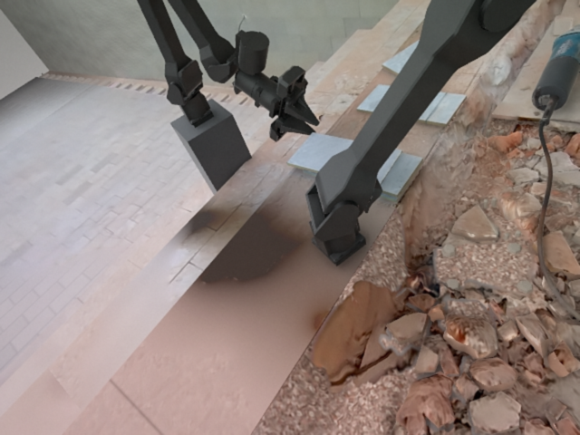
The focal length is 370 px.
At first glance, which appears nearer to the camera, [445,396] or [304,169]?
[445,396]

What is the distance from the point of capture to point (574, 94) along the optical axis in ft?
2.356

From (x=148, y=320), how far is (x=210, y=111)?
1.791 feet

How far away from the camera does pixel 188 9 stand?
716mm

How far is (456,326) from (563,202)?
287 mm

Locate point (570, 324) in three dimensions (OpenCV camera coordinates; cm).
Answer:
(36.0, 13.8, 47.0)

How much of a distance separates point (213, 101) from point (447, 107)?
0.630 metres

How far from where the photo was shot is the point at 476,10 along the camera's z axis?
1.063 feet

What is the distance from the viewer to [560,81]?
2.217 feet

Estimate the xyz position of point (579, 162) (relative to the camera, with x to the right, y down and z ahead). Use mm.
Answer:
(503, -95, 636)

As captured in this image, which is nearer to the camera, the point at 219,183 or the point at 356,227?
the point at 356,227

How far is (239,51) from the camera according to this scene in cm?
72.5

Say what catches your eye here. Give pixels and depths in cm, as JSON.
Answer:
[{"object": "teal angle grinder", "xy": [547, 88], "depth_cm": 68.0}]

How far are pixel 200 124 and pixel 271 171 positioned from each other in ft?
0.743

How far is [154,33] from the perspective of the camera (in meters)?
0.807

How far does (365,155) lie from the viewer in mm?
445

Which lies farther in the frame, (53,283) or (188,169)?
(188,169)

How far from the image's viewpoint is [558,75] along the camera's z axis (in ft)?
2.245
